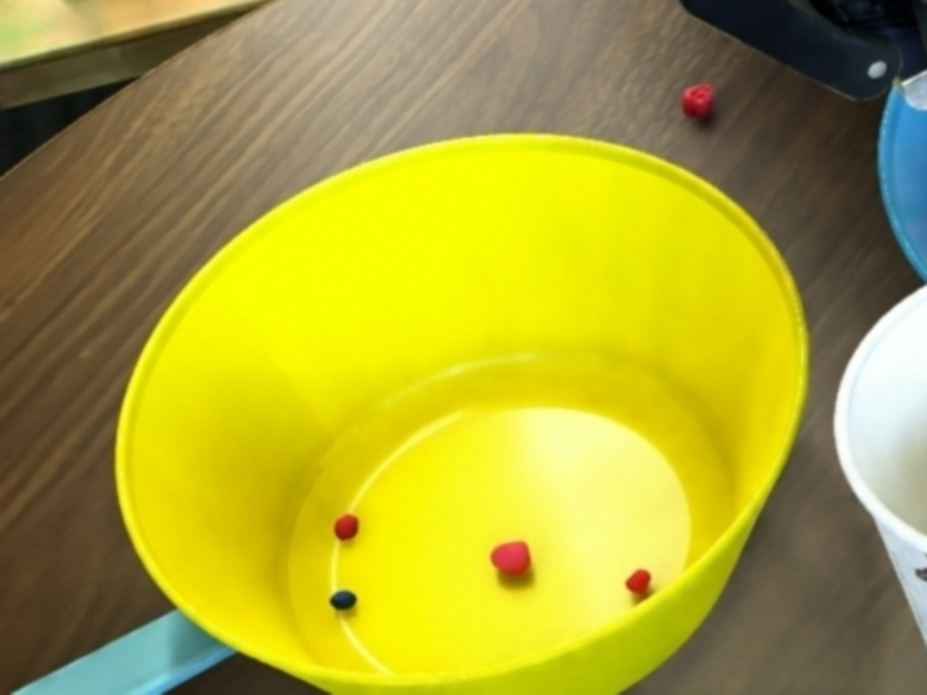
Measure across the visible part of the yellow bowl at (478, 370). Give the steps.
True size ≈ 17.3 cm
Opposite edges: (120, 414), (803, 414)
Apparent size = 803 − 120 = 683 px
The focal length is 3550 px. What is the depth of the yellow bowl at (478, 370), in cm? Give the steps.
Distance from the camera = focal length × true size / apparent size = 3550 × 17.3 / 683 = 89.9 cm
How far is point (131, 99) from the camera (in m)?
1.072
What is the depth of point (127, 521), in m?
0.867
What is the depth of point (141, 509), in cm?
87.6
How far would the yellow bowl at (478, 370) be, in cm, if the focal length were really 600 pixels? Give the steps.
Distance from the camera = focal length × true size / apparent size = 600 × 17.3 / 683 = 15.2 cm
